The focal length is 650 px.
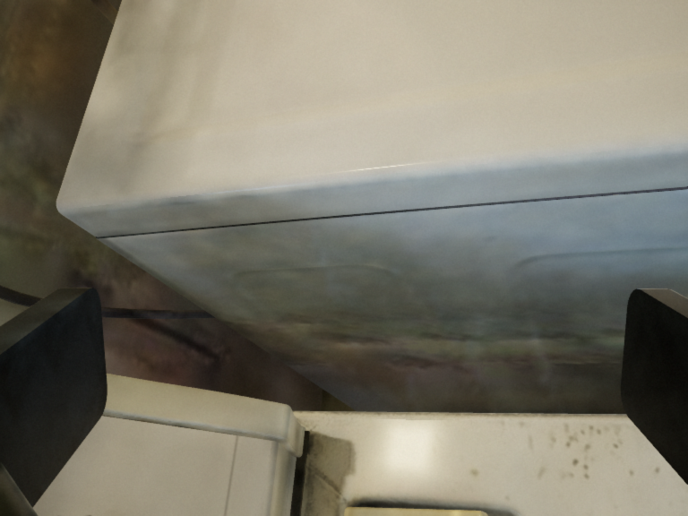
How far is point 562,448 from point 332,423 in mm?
123

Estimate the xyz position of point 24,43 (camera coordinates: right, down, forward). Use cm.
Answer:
(-35.1, -23.6, 71.7)

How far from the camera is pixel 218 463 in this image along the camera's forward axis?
301mm

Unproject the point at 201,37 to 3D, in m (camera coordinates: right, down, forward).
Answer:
(-0.093, -0.143, 0.423)

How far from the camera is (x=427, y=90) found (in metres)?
0.337

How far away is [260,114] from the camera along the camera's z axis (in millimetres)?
374

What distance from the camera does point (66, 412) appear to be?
0.093 meters

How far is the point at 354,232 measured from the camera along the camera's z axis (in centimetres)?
38.2

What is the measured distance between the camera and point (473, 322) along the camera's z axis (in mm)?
502

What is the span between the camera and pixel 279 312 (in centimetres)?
53.1

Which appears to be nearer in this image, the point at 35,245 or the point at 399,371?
the point at 399,371

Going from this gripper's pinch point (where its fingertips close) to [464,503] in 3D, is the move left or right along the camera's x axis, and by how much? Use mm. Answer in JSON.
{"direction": "right", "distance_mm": 57}

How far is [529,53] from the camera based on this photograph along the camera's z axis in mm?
325

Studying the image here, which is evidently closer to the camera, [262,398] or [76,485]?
[76,485]

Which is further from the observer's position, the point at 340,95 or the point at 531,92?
the point at 340,95

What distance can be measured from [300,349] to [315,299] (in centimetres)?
13.7

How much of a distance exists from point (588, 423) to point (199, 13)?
0.345 m

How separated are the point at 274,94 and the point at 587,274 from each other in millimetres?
219

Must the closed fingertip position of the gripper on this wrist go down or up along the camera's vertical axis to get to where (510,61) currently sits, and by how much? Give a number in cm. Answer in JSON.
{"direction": "up", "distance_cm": 11.0}

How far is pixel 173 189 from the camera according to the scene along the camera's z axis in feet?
1.213

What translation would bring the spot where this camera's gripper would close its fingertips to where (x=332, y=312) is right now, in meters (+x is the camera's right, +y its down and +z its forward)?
(-0.012, 0.031, 0.397)

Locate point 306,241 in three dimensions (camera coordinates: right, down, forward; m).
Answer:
(-0.023, -0.010, 0.400)

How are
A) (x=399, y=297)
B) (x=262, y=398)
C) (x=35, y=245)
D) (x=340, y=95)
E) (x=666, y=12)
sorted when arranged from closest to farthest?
(x=666, y=12), (x=340, y=95), (x=399, y=297), (x=35, y=245), (x=262, y=398)

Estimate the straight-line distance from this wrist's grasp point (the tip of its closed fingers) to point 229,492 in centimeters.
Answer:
21.0

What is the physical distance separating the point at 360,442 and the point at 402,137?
165 mm

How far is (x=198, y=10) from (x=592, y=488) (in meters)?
0.371

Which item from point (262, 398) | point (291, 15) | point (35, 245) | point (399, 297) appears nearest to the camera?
point (291, 15)
